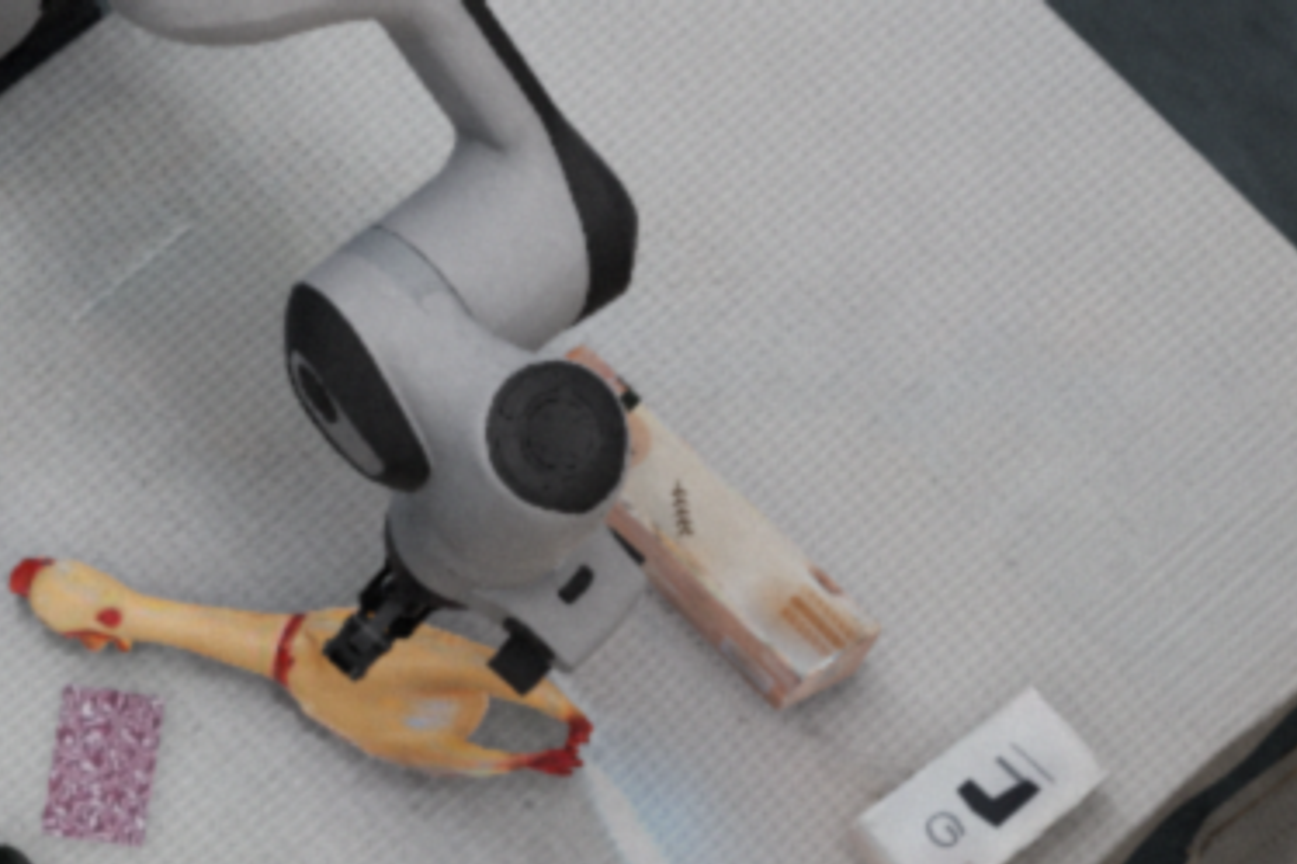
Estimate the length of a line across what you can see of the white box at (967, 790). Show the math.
Real size ≈ 7.1 cm
Endpoints: (939, 756), (1018, 853)
Size in pixels = sqrt((1018 - 939)^2 + (853 - 756)^2) = 125 px
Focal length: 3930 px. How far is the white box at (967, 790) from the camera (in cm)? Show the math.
Distance from the camera = focal length * real size / size in pixels = 3930 * 7.1 / 125 = 223.2 cm
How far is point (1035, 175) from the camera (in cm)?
238.1
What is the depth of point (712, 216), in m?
2.352
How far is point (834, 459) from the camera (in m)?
2.325
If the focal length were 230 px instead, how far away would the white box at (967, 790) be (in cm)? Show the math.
Distance from the camera = focal length * real size / size in pixels = 230 * 7.1 / 125 = 13.1 cm
